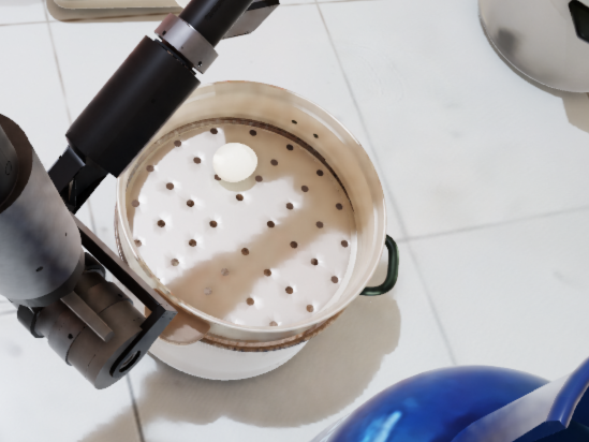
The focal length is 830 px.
Of the spot at pixel (178, 234) and the spot at pixel (170, 93), the lower depth value goes to the spot at pixel (170, 93).
The estimated depth of the spot at pixel (101, 150) from the camera is 587mm.
Between the perforated steamer basket near (265, 197) and the spot at pixel (131, 336), the greater distance from the camera belongs to the perforated steamer basket near (265, 197).
The spot at pixel (93, 367) and the spot at pixel (227, 245) differ in depth, and the closer of them is the spot at pixel (93, 367).
From the viewpoint of this photo, the spot at pixel (118, 199) is 803mm away.
Going straight from the spot at pixel (178, 234) to the perforated steamer basket near (265, 197) covers 110mm.
